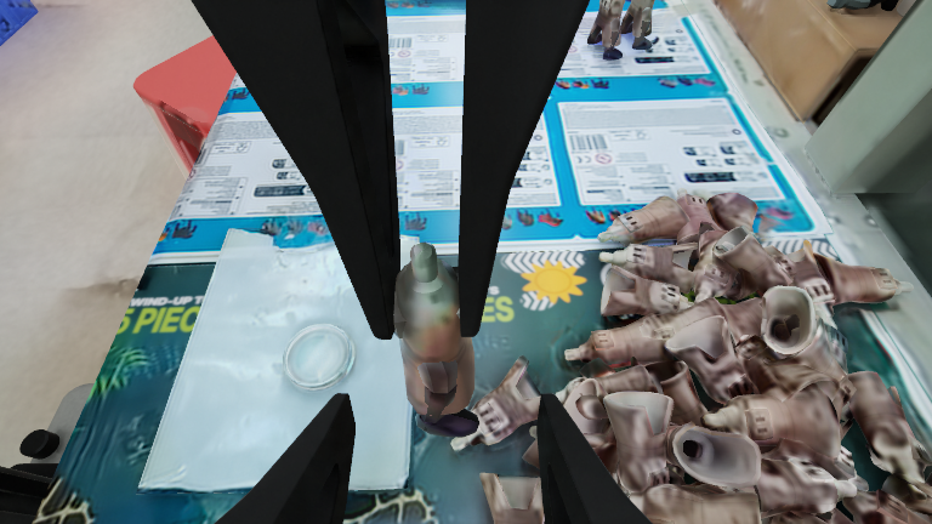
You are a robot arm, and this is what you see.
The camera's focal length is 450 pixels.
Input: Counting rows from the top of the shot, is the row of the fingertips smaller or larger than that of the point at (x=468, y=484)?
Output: The row number is smaller for the fingertips.
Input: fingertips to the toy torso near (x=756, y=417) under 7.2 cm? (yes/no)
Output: no
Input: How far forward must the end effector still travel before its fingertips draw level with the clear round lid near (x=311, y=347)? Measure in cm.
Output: About 10 cm.
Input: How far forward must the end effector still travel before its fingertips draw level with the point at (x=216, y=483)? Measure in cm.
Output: 4 cm ahead.
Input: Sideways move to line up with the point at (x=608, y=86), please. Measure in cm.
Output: 12 cm to the right or so.
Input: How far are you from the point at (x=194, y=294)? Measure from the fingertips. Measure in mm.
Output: Something like 210 mm.
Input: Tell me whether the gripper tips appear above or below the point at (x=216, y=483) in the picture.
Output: In the picture, the gripper tips are above the point at (x=216, y=483).
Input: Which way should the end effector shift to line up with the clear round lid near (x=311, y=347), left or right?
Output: From what I can see, left.
